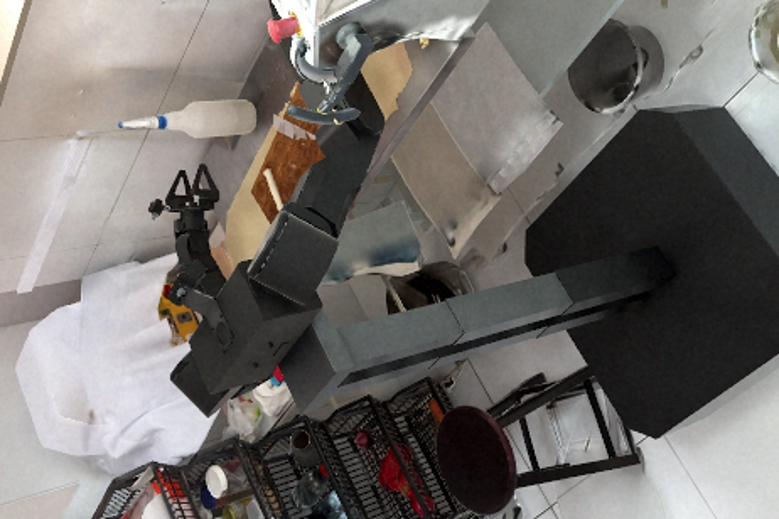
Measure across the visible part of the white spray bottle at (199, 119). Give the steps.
True span ≈ 21.9 cm
Endpoints: (167, 121), (256, 116)
Apparent span = √((256 - 167)² + (121 - 116)²) = 89 px
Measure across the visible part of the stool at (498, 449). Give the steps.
True span ≈ 46.1 cm
Endpoints: (440, 470), (601, 414)
Apparent span = √((601 - 440)² + (470 - 414)²) = 170 px
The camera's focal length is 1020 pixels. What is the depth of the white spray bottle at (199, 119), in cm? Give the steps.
Distance = focal length × true span / apparent span = 1020 × 21.9 / 89 = 251.0 cm
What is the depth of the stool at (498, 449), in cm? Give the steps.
Distance = focal length × true span / apparent span = 1020 × 46.1 / 170 = 276.6 cm
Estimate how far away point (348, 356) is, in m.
1.719
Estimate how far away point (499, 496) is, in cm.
250.3
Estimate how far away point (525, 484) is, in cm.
254.7
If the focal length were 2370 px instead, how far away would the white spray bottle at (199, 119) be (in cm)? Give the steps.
Distance = focal length × true span / apparent span = 2370 × 21.9 / 89 = 583.2 cm
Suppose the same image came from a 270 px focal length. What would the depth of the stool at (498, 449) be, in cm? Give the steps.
Distance = focal length × true span / apparent span = 270 × 46.1 / 170 = 73.2 cm
